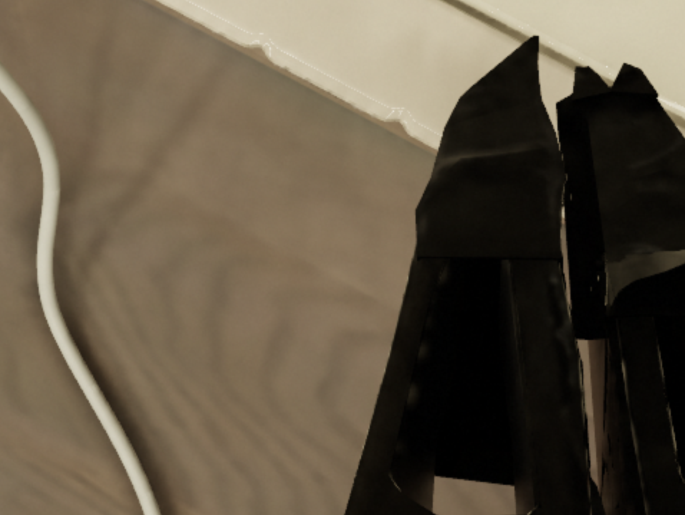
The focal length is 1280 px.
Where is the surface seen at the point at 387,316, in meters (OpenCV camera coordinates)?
(0.021, 0.028, 0.608)

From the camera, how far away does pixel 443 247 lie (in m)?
0.09

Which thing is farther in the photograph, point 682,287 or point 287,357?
point 287,357

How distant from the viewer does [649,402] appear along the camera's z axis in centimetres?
8.0

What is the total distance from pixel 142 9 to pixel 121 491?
23.3 cm

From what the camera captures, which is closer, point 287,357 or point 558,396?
point 558,396

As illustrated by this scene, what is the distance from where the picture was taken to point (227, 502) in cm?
62.1

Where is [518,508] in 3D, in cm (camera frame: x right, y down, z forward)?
(1.3, 1.9, 9.4)

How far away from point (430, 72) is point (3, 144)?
0.48m

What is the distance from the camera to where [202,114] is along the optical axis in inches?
23.99

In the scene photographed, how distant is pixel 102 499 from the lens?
626mm

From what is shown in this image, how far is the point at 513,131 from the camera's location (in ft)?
0.34

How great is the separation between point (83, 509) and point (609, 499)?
0.56 metres

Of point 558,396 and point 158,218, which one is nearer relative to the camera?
point 558,396

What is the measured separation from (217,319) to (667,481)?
54.7cm

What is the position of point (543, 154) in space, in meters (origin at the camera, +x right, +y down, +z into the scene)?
(0.016, -0.008, 0.101)

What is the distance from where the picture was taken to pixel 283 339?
2.012ft

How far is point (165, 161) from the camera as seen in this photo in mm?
612

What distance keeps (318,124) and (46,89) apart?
13.2cm

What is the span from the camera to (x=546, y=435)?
7.8 cm

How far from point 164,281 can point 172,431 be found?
0.07m
